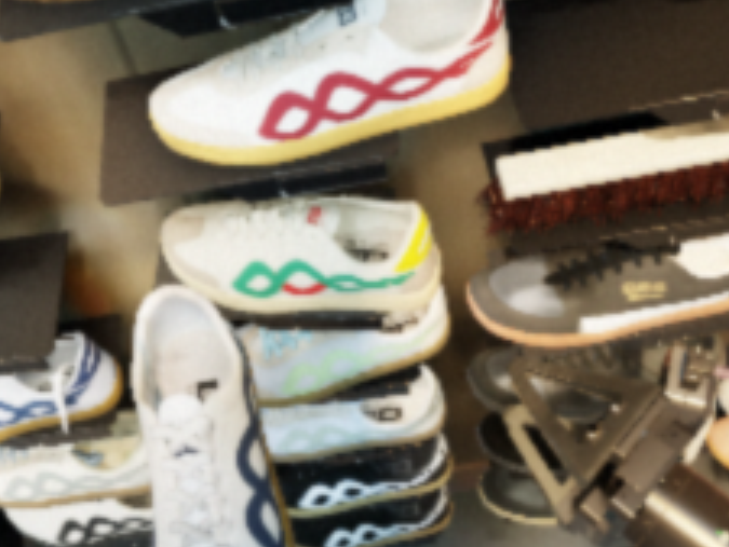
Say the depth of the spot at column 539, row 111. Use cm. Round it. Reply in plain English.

Somewhere near 63cm.

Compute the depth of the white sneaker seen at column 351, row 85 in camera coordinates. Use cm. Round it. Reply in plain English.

Close to 59cm.

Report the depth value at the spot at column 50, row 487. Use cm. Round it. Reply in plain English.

Roughly 99cm.

